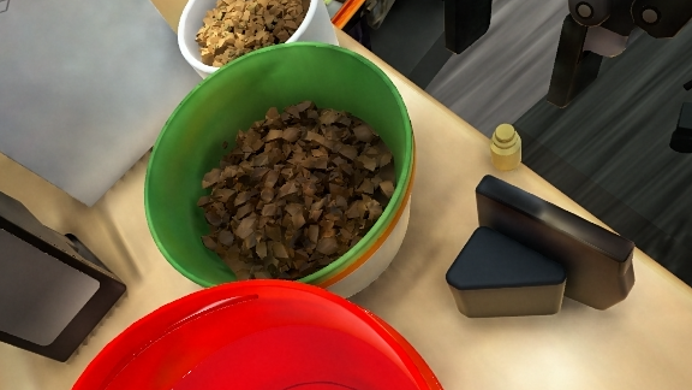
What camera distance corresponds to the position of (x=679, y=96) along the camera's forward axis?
4.269 ft

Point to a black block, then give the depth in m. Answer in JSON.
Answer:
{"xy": [517, 259], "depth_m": 0.200}

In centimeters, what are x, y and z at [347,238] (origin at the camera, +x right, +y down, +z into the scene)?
(0.1, 1.9, 23.7)

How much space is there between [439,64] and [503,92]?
193 millimetres

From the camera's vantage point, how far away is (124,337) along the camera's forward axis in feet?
0.626

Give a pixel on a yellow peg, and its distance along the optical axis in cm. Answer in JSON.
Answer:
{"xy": [501, 139], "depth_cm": 24.5}

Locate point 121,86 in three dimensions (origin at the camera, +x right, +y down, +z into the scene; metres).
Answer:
(-0.125, -0.061, 0.303)

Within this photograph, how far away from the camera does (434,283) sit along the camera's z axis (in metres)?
0.250

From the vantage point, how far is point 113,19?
279 millimetres

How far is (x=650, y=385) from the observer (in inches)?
8.25

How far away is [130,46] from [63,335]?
0.156 metres

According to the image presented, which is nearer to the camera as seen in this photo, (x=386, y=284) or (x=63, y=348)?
(x=386, y=284)

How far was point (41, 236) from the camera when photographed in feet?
0.838

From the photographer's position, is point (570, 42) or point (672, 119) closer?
point (570, 42)

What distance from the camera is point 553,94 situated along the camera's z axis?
19.4 cm

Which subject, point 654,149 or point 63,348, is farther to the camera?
point 654,149

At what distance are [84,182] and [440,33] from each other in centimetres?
126.9

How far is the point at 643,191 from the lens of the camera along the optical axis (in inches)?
48.29

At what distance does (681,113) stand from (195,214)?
110.6 cm

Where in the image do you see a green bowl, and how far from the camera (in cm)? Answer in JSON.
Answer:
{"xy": [341, 77], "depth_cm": 25.6}
